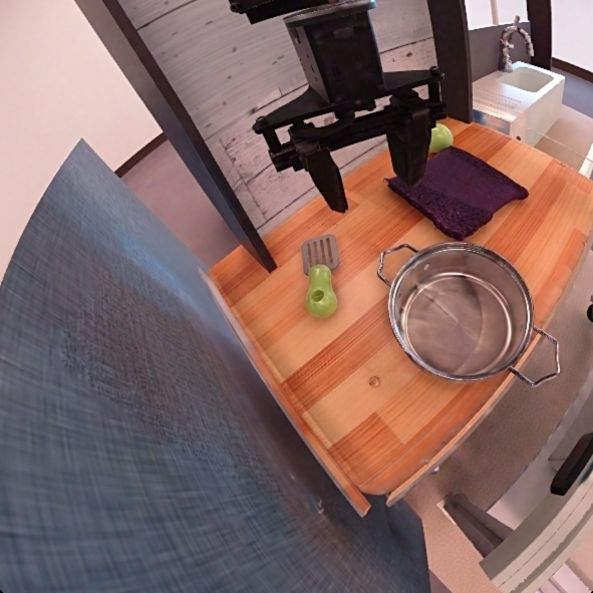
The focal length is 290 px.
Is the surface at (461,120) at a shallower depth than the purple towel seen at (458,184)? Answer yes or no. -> No
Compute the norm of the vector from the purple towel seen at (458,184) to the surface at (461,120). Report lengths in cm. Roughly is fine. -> 16cm
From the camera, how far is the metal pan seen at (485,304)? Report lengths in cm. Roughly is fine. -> 18cm
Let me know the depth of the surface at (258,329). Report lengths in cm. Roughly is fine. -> 24cm
